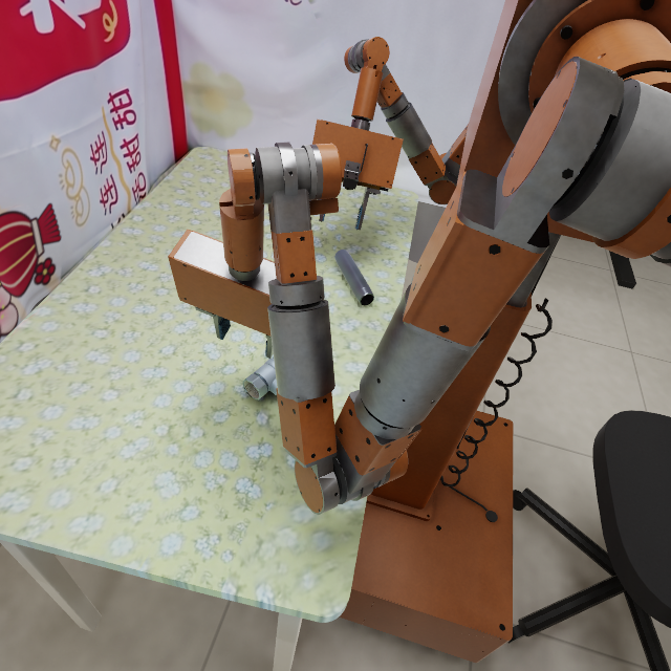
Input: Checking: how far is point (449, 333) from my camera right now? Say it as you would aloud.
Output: three hundred twenty-one millimetres
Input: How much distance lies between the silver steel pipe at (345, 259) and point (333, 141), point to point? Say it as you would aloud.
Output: two hundred sixteen millimetres
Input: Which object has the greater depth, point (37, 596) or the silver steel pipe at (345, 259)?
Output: point (37, 596)
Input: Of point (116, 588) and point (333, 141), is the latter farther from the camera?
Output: no
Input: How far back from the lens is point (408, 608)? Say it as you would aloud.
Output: nine hundred eighty-eight millimetres
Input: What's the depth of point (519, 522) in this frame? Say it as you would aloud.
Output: one thousand four hundred twenty-five millimetres
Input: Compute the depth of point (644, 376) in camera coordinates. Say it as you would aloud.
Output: one thousand nine hundred twenty-two millimetres
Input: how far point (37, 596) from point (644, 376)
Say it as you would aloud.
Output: two thousand one hundred forty millimetres
